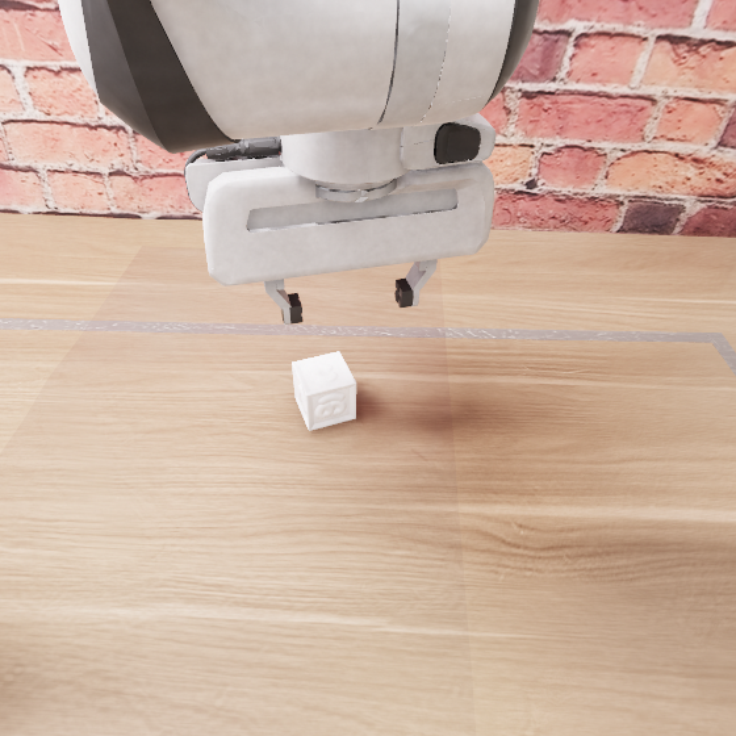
**The spot at [270, 289] and the small white box @ [327, 402]: which one is nearer to the camera?**
the spot at [270, 289]

**I need to know if the spot at [96, 115] is closer than 200 cm to the camera. (Y/N)**
Y

**I need to know: is the spot at [526, 366] over 120 cm from the camera? (Y/N)**
N

**How much distance separates the camera from the spot at [16, 175]?**
about 86.1 cm

**Between the spot at [50, 117] and the spot at [299, 161], which is further from where the shot was taken?**
the spot at [50, 117]

**Is the spot at [622, 318] less than 100 cm out from the lens? (Y/N)**
Y

**I need the actual distance from the small white box @ [327, 402] to the spot at [50, 117], not the on-screen one.**
about 62.5 cm

**Quick check: how far is the spot at [526, 366] from the spot at [622, 318]?**
about 16.9 cm

